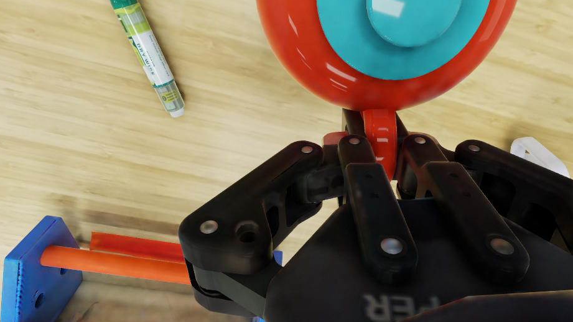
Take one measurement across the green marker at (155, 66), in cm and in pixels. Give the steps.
Physical size ≈ 9.7 cm
Edges: (126, 6), (180, 115)
Apparent size = √((180 − 126)² + (115 − 6)²) = 122 px
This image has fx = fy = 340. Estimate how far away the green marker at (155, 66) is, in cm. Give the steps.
Distance from the camera = focal length × physical size ÷ apparent size = 340 × 9.7 ÷ 122 = 27.0 cm
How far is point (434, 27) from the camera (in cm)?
10.2
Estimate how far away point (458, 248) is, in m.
0.086
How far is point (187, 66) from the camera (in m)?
0.307
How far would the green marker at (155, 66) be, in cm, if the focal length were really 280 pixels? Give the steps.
Distance from the camera = focal length × physical size ÷ apparent size = 280 × 9.7 ÷ 122 = 22.3 cm
